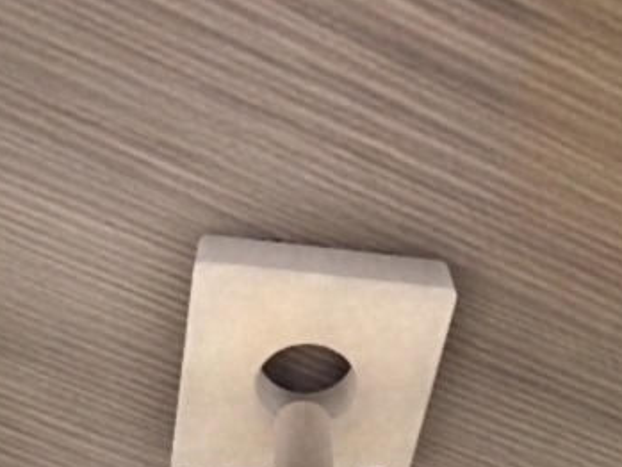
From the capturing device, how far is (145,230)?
15.3cm

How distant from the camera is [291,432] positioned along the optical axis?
0.14m

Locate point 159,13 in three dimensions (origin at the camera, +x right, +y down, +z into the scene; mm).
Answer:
(-23, -34, 136)

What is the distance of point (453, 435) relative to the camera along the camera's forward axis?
0.574ft

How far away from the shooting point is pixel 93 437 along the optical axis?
0.17 m

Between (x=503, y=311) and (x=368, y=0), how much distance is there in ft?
0.20

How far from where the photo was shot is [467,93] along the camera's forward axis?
14.3 cm

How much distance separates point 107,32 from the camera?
0.14 meters

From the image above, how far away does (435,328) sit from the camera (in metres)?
0.15

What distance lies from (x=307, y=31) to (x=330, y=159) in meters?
0.02

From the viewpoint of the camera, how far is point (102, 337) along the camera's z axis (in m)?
0.16

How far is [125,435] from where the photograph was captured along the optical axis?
6.83 inches

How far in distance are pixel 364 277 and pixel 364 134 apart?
0.91 inches

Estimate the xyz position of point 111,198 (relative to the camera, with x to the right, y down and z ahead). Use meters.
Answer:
(-0.034, -0.006, 0.150)

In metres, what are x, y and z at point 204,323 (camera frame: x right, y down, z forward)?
(-0.018, 0.015, 0.149)

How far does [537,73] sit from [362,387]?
0.196 ft

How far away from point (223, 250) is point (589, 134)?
0.205ft
